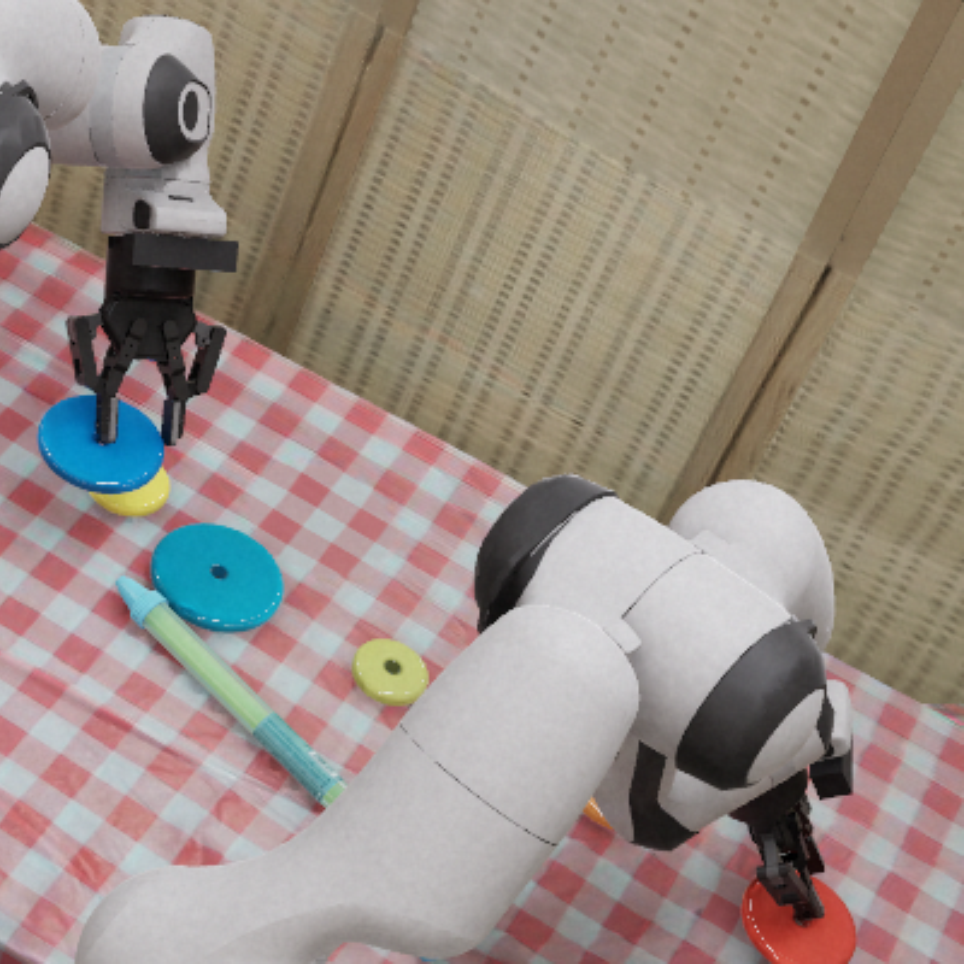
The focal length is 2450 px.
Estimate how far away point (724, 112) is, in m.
2.29
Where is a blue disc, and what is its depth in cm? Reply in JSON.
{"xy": [83, 449], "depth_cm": 203.0}
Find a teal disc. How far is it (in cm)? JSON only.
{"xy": [251, 603], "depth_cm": 207.8}
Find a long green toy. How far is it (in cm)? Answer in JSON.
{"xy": [271, 731], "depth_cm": 197.1}
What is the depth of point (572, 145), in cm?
239.7
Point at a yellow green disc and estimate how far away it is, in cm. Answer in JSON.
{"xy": [372, 656], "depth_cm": 207.0}
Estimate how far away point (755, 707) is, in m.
1.34
